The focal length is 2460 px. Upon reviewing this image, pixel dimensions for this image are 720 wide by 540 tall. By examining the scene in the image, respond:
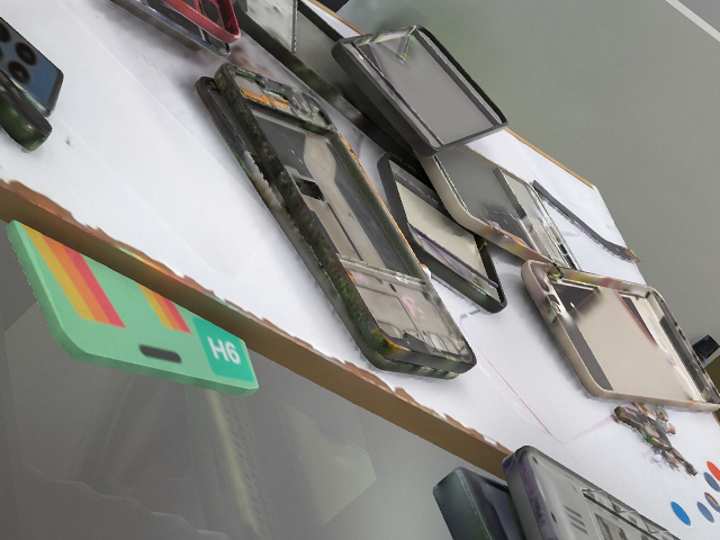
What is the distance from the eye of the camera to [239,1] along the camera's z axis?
3.812ft

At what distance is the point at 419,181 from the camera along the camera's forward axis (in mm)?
1189

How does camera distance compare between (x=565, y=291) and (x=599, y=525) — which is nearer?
(x=599, y=525)

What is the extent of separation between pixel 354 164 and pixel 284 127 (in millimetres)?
42

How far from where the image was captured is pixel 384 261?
1067mm

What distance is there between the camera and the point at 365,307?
1002 mm

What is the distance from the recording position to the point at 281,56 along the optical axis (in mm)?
1168

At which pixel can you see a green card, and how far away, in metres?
[109,303], 0.885 metres

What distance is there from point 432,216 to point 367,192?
79 millimetres

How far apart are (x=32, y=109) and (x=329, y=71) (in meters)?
0.319

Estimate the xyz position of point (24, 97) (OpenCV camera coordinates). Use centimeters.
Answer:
(-12.4, -6.4, 91.0)

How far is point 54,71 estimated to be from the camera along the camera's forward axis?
94.7 centimetres

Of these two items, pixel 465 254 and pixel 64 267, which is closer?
pixel 64 267

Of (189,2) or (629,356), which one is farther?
(629,356)

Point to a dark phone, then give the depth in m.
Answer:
[482, 513], 0.908 m

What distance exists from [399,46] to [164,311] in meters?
0.385

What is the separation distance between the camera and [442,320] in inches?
41.92

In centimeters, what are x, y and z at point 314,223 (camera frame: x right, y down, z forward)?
(-1.9, -1.9, 102.3)

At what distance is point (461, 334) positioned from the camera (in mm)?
1062
